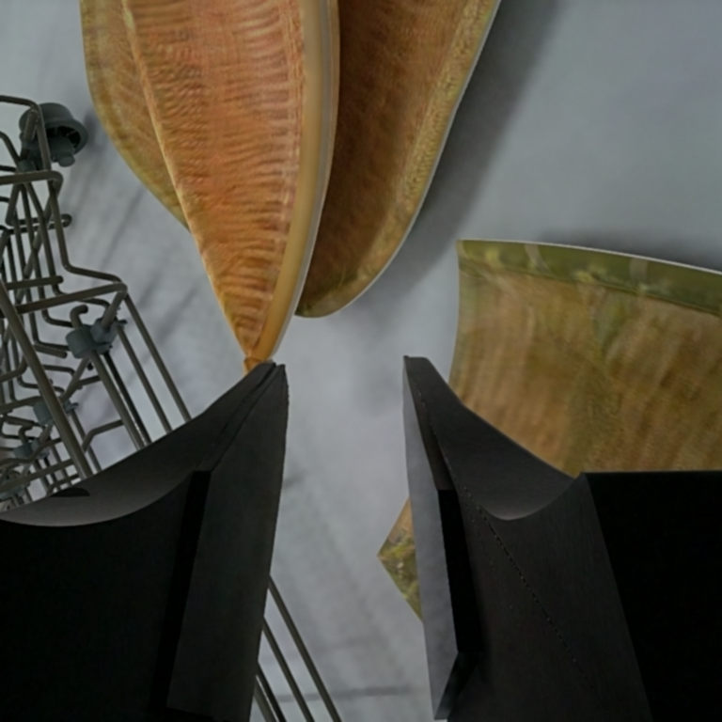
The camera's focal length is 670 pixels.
What margin of depth does the wire dish rack located at (x=51, y=123) have over the point at (x=294, y=274)?
A: 7.6 centimetres
B: 15.1 centimetres
C: 59.9 centimetres
D: 30.1 centimetres
B
what is distance of the point at (x=442, y=571) to the camera
A: 8.2 centimetres
B: 14.2 centimetres
A
How far off is the point at (x=369, y=104) from whoever took this picture?
A: 38.2 centimetres
B: 21.4 centimetres
B
What's the range from the camera to the orange leaf shaped plate located at (x=245, y=126)?
A: 40.6 centimetres
B: 24.1 centimetres
C: 14.3 centimetres
B
How far from the camera would you say the point at (x=583, y=308) is?
A: 4.4 centimetres
B: 16.5 centimetres
C: 8.5 centimetres
D: 2.3 centimetres
B
